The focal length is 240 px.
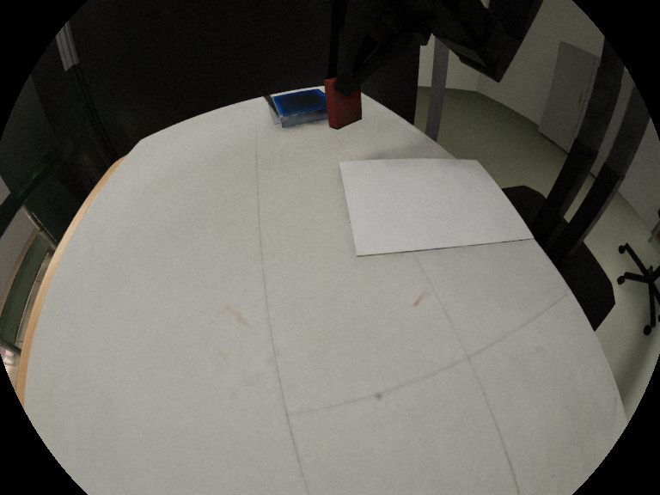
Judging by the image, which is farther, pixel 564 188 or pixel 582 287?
pixel 582 287

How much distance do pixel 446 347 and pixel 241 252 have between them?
13.5 centimetres

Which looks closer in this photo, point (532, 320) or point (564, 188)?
point (532, 320)

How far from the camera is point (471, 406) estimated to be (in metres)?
0.080

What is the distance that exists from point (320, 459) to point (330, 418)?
0.020 meters

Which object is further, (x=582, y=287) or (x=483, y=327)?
(x=582, y=287)

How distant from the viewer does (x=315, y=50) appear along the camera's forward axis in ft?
3.269

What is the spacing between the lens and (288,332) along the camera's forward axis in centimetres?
11.4

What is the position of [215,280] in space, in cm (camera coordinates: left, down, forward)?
(7.2, 2.1, 13.7)

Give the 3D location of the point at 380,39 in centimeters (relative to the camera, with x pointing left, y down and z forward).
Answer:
(-4.0, -16.6, 13.6)

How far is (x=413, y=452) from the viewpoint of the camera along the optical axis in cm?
7.1

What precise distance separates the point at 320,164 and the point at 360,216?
0.270ft

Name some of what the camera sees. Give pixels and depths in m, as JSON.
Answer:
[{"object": "red rectangular block", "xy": [351, 113], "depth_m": 0.181}, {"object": "shallow blue box", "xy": [309, 103], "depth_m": 0.301}, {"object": "white paper card", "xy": [392, 219], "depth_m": 0.157}]

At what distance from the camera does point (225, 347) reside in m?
0.109

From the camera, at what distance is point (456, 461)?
6.4 cm

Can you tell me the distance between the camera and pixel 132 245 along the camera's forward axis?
0.544ft

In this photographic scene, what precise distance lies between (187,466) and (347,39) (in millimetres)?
273

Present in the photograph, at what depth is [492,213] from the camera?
0.514 ft
